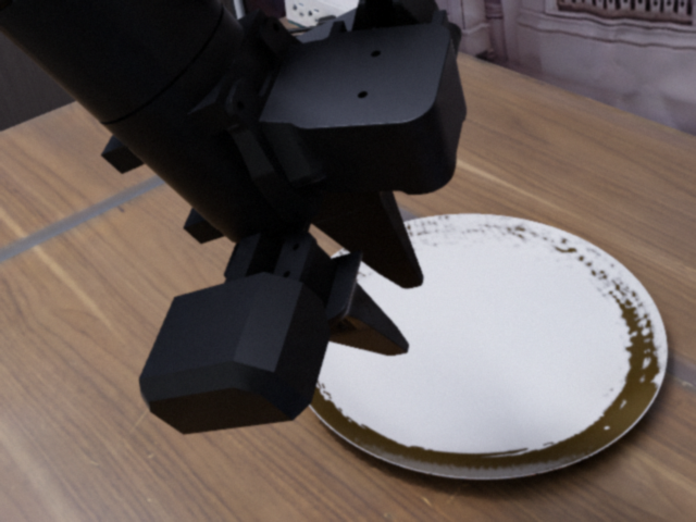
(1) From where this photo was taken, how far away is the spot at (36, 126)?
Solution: ~88.6 cm
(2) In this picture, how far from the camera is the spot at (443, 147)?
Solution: ~25.0 cm
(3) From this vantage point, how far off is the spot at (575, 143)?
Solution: ~77.3 cm
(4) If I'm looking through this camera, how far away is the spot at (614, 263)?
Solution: ~61.3 cm
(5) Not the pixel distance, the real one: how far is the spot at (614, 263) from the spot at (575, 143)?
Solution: ~19.8 cm
